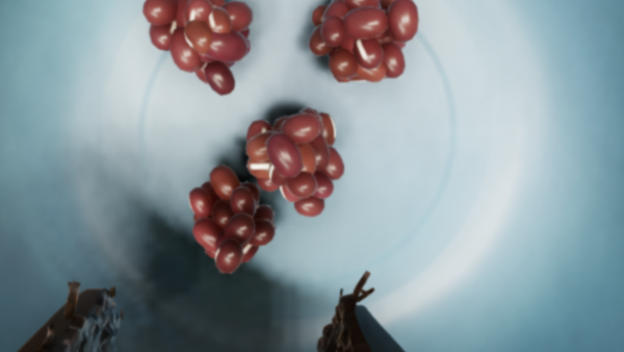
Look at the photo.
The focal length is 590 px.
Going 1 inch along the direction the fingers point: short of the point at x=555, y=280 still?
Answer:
Yes.
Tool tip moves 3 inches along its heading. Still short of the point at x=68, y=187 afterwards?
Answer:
No.
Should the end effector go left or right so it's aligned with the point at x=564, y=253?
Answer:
right
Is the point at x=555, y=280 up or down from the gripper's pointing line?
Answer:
down
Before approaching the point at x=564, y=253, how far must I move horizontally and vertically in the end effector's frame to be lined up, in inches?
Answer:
right 3.2 and down 0.8
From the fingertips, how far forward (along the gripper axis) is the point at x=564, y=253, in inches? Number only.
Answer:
1.6
